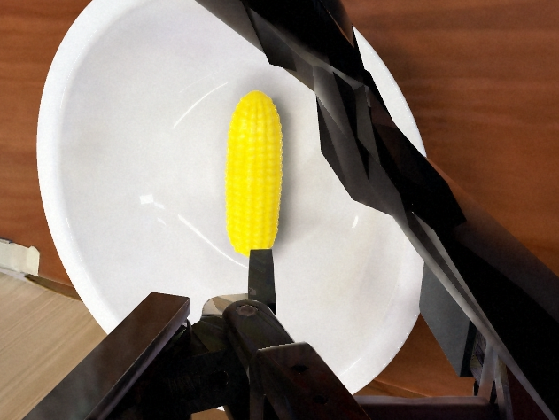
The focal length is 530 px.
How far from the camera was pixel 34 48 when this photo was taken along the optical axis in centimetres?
35.7

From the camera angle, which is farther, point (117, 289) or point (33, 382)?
point (33, 382)

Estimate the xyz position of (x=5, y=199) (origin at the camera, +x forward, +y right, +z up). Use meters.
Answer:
(0.418, -0.217, 0.008)

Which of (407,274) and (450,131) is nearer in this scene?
(407,274)

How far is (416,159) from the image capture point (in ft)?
0.060

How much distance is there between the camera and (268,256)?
15.8 centimetres

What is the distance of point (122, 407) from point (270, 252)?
7.7 centimetres

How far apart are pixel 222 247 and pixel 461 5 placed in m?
0.183

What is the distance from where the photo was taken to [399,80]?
25.1 centimetres

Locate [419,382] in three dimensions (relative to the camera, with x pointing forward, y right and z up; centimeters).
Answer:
(29.0, 7.7, -9.5)

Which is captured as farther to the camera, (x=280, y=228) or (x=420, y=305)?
(x=280, y=228)

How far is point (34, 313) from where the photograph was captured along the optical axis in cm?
40.3

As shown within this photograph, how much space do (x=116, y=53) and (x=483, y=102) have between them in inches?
6.88

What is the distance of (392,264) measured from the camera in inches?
9.05

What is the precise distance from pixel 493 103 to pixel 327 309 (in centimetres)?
12.8

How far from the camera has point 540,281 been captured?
0.056ft

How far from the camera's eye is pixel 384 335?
21.2 centimetres
